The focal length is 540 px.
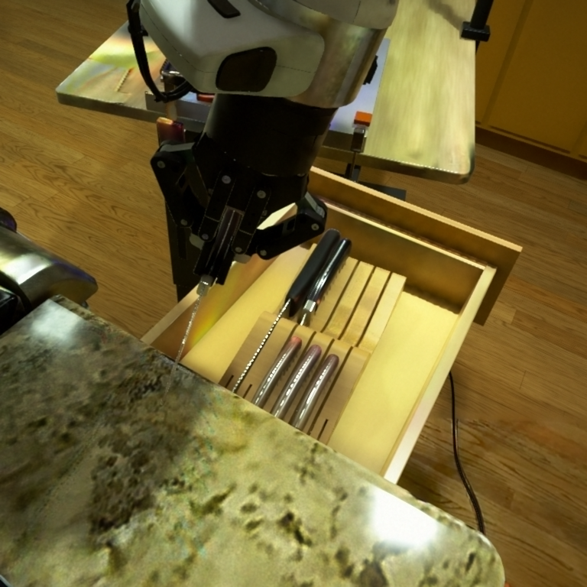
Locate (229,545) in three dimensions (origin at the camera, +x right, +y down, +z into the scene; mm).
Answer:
(-41, 162, 348)

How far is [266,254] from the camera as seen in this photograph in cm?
40.9

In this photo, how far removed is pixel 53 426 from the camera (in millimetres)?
396

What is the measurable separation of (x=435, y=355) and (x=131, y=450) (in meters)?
0.412

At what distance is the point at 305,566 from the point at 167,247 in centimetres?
166.1

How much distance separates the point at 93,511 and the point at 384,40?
999 millimetres

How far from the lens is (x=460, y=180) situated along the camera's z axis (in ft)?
2.681

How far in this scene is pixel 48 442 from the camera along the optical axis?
15.24 inches

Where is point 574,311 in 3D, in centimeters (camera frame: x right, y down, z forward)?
(97.2, 6.2, 186.8)

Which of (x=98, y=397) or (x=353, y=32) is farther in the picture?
(x=98, y=397)

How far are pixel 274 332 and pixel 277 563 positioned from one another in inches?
11.84

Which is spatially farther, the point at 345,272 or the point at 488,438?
the point at 488,438

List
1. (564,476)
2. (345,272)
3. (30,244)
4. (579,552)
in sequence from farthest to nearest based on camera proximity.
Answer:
(564,476) > (579,552) > (345,272) > (30,244)

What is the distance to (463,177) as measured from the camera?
81.4cm

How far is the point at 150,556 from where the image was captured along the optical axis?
34.0 cm

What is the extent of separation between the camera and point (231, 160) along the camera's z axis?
1.183 feet

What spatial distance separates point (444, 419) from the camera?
1.517m
